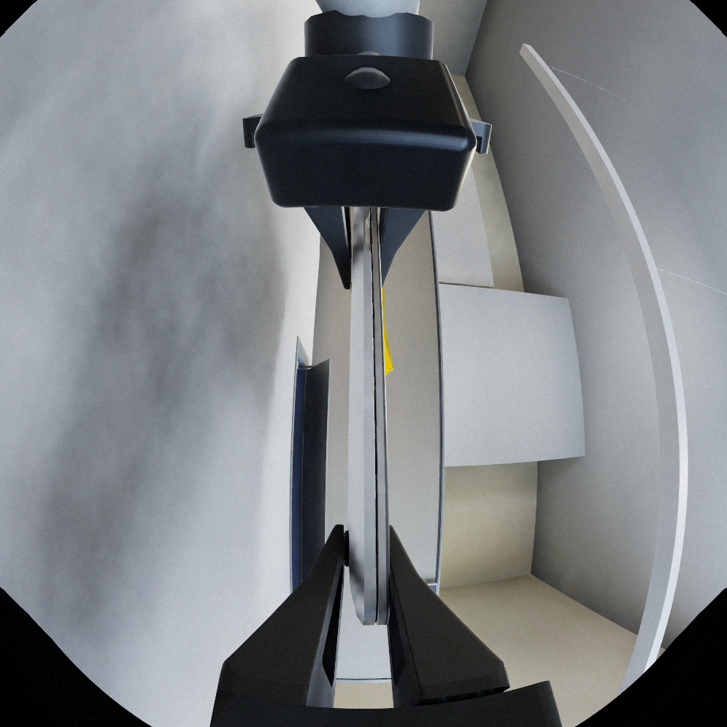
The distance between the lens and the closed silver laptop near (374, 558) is 8.7 centimeters.
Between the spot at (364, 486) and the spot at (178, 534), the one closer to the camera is the spot at (364, 486).
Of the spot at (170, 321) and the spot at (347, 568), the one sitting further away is the spot at (347, 568).
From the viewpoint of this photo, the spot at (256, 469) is 26.2 centimeters away.
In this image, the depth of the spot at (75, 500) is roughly 6.4 centimeters.
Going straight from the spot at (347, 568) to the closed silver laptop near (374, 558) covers 60.7 centimeters.
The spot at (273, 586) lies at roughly 29.0 centimeters from the camera.
